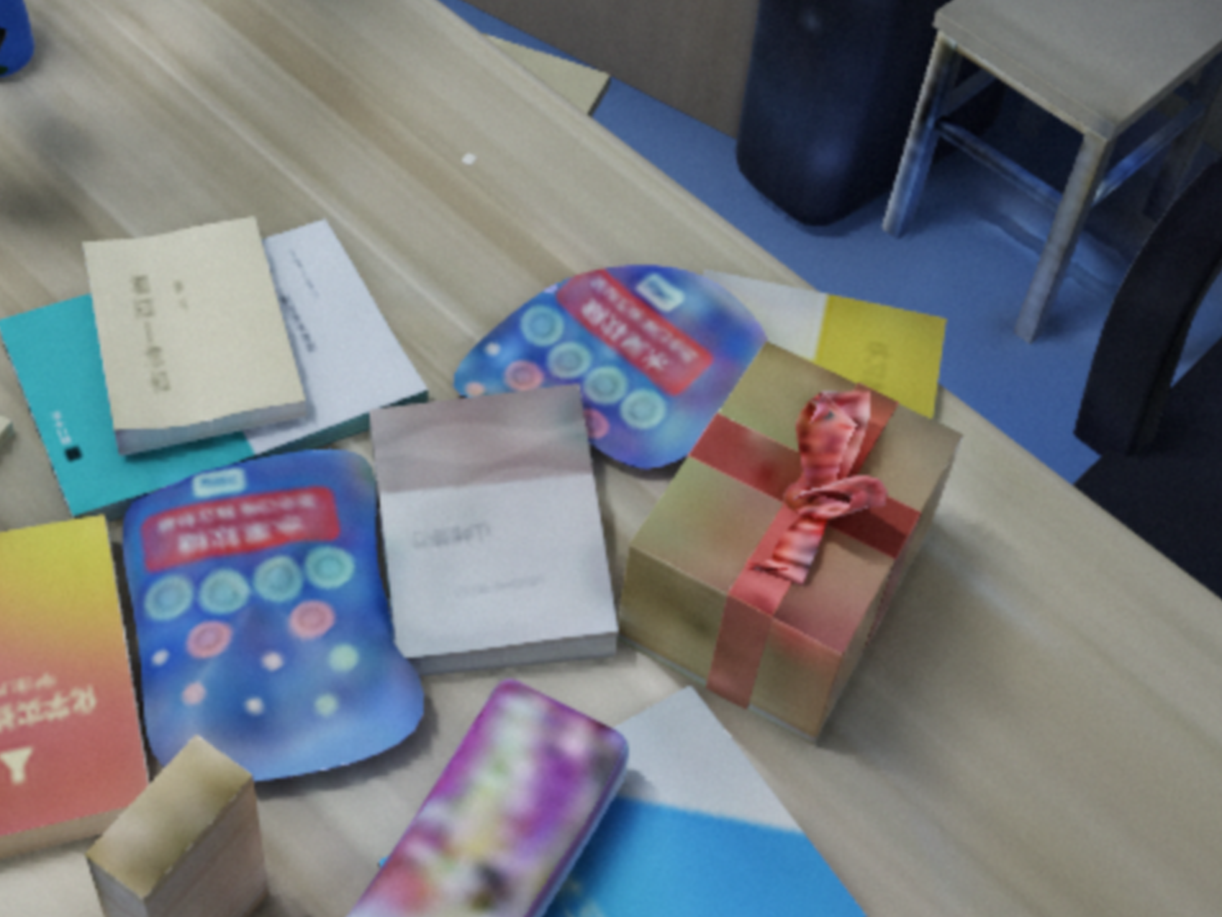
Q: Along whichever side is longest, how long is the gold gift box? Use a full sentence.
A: From one end to the other, the gold gift box is roughly 9.4 inches.
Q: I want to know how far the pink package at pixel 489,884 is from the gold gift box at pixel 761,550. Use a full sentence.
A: The actual distance between the pink package at pixel 489,884 and the gold gift box at pixel 761,550 is close to 10.7 inches.
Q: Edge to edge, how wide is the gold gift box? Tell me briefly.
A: For the gold gift box, the width is 6.6 inches.
